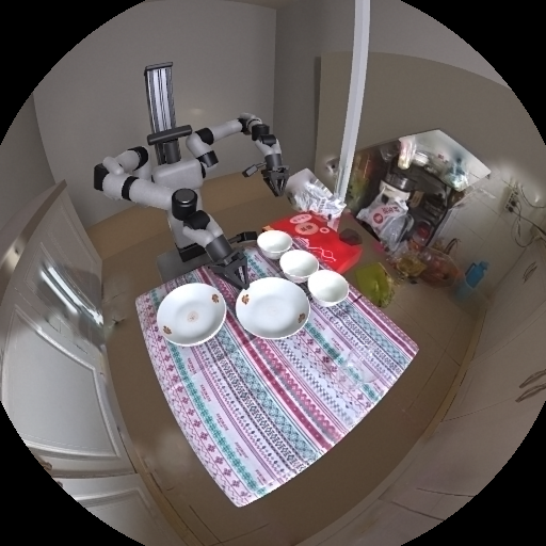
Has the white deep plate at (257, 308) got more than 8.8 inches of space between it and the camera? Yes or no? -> yes
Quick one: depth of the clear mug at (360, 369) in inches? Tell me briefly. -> Somewhere near 15.4 inches.
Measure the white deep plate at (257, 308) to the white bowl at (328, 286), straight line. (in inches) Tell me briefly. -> roughly 8.0 inches
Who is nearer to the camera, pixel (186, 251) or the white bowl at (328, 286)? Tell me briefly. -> The white bowl at (328, 286), I think.
